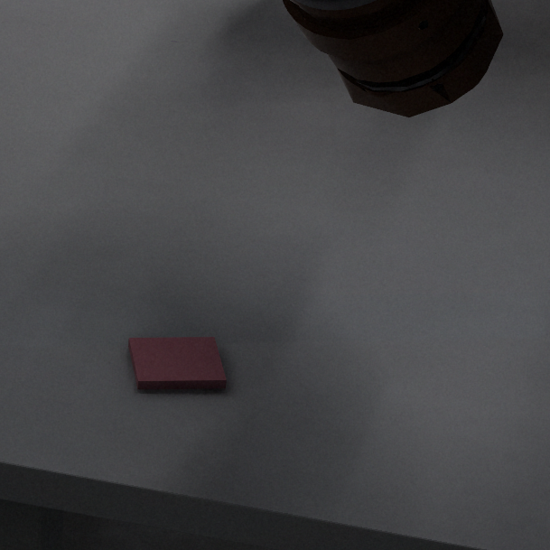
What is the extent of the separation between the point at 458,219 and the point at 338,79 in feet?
0.801

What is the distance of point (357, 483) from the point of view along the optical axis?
143.7 centimetres

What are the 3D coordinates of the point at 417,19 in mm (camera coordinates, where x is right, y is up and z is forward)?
(77, 138, 1374)

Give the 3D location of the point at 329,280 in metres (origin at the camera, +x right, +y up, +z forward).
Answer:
(0.035, -0.004, 1.656)

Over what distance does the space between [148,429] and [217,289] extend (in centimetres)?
18.3

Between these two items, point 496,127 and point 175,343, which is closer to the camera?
point 175,343

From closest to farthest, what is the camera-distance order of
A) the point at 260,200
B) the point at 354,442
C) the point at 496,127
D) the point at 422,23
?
1. the point at 422,23
2. the point at 354,442
3. the point at 260,200
4. the point at 496,127

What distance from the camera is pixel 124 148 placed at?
181.2cm

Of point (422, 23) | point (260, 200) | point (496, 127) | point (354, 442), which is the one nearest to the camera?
point (422, 23)

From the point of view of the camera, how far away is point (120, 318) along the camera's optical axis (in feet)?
5.210

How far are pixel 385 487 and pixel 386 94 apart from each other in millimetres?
222

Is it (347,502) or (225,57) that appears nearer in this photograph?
(347,502)

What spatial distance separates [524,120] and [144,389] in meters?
0.514

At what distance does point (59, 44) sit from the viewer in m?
1.972

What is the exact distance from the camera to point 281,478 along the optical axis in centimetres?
143.6

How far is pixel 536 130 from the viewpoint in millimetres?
1897

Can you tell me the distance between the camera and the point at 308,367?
1552 millimetres

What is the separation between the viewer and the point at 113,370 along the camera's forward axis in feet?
5.017

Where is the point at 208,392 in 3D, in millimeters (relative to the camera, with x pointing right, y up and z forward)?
(-40, -70, 1515)

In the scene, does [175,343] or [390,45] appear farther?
[175,343]

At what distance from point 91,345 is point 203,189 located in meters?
0.240

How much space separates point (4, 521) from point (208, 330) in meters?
0.185

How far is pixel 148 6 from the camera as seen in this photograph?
6.749 ft
